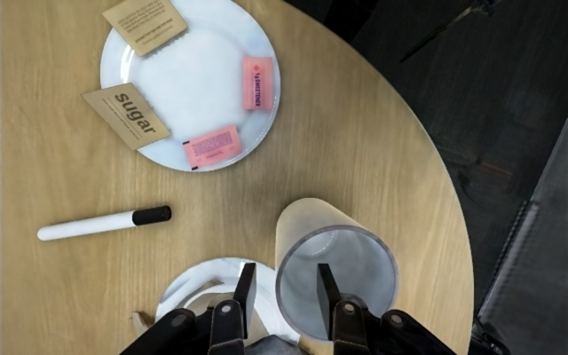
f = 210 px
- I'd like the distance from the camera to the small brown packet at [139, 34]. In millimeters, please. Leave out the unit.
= 220
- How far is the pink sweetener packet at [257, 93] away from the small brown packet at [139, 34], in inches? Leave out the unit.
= 5.2
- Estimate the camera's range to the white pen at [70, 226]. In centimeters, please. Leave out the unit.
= 23.6
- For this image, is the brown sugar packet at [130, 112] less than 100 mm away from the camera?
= Nope
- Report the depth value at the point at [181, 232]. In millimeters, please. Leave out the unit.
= 261
